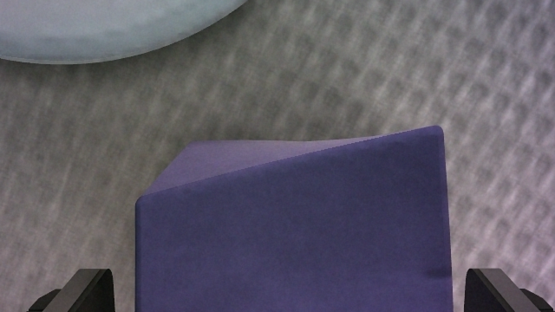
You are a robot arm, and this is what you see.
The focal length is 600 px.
To touch the spot at <397, 118>, the robot must shift its gripper thirty-four millimetres right, thirty-nine millimetres up and forty-four millimetres forward.
With respect to the fingers, the spot at <548, 188> is located on the right.
The spot at <545, 48> lies roughly one hundred eight millimetres from the fingertips.
Only counting the approach direction, the spot at <548, 188> is forward of the fingertip plane by forty-four millimetres.
